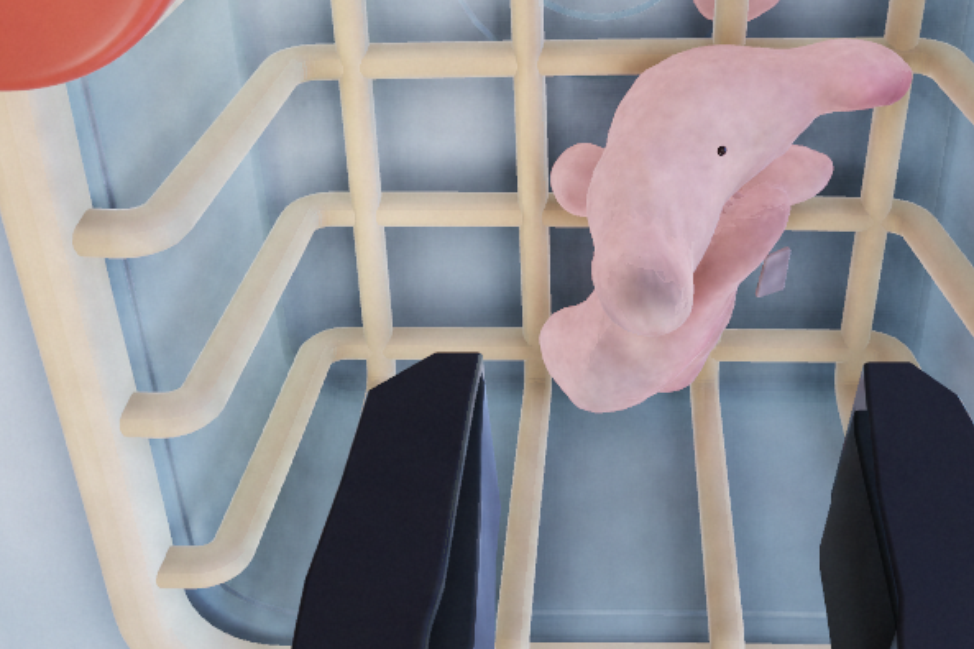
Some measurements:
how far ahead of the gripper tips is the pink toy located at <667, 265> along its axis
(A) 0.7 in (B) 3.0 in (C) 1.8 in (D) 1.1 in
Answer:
D
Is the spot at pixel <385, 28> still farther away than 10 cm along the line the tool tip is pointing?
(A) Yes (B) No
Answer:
B
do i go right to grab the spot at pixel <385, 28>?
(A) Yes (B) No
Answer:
B
